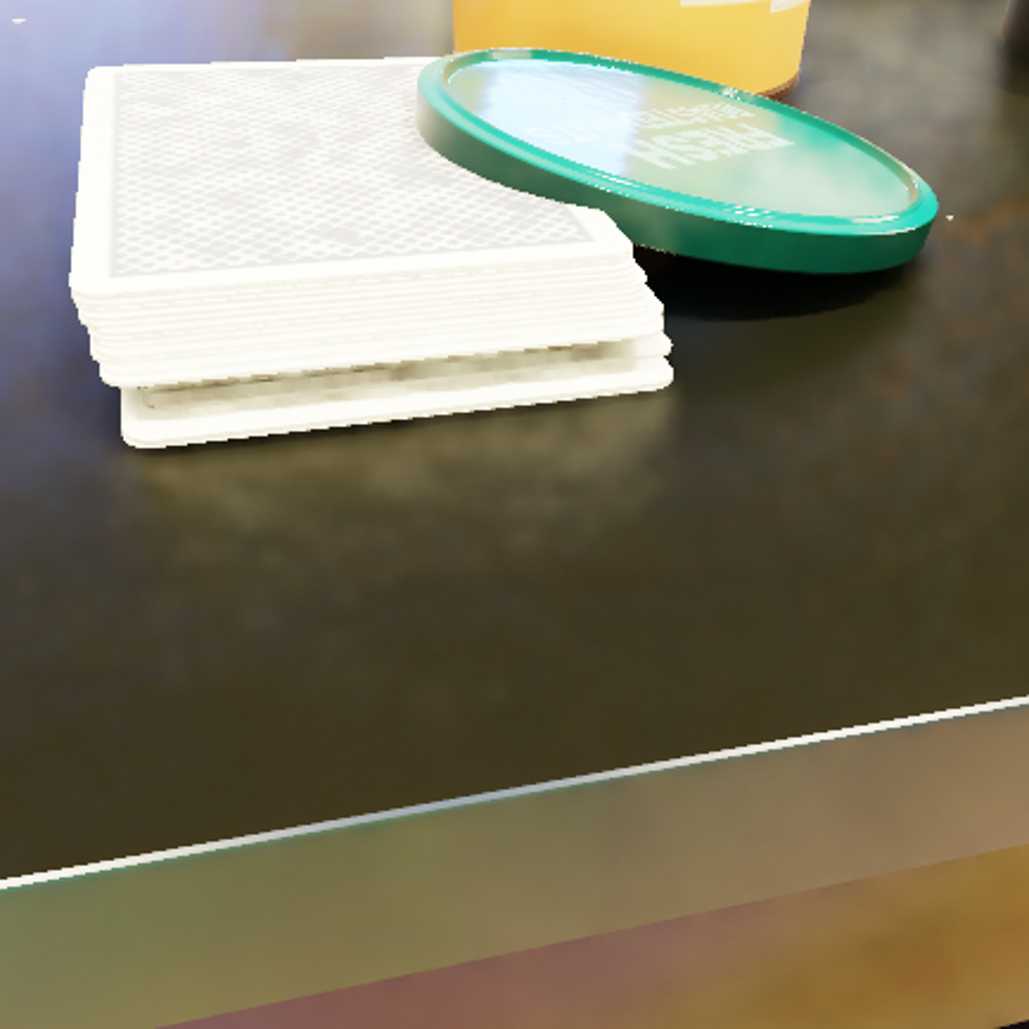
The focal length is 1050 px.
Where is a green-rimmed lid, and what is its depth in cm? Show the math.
Pixel: (665, 167)
Opposite edges: (415, 97), (931, 226)
Apparent size = sqrt((931 - 415)**2 + (226 - 97)**2) = 532 px
Actual size ~ 8.0 cm
Distance = focal length * actual size / apparent size = 1050 * 8.0 / 532 = 15.8 cm
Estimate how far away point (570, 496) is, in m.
0.120
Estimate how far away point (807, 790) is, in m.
0.098
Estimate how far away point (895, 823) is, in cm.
10.6
